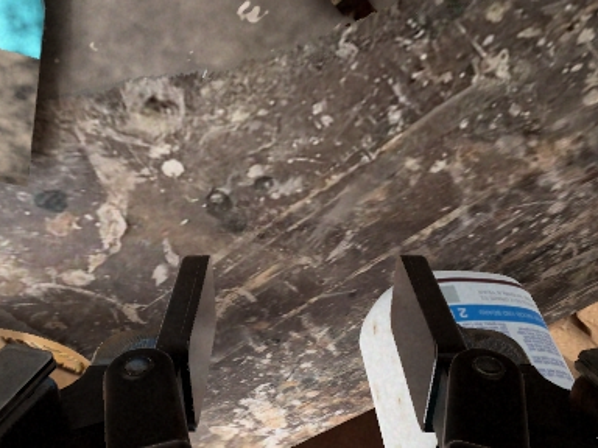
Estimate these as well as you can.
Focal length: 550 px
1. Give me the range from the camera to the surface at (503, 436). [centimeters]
Roughly 8.1 cm from the viewpoint.
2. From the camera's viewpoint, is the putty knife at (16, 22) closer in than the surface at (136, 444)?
no
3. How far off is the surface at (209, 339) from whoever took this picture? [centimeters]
Maybe 12.8 cm.
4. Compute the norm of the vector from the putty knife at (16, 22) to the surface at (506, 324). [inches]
They're about 12.6 in apart.
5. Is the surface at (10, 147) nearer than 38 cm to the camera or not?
yes
